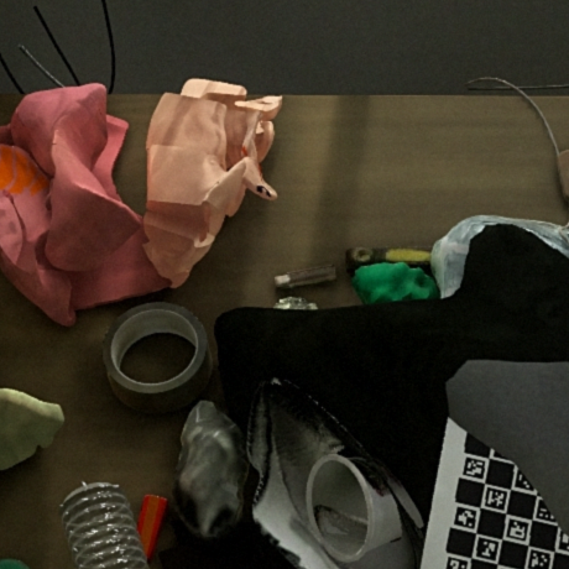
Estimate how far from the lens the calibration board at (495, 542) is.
172 centimetres

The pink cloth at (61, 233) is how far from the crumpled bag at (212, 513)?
29 centimetres

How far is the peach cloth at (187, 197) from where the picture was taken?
195 centimetres

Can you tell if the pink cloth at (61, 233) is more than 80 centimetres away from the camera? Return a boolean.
true

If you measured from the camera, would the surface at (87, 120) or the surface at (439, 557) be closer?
the surface at (439, 557)

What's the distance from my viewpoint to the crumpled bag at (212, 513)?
185 centimetres

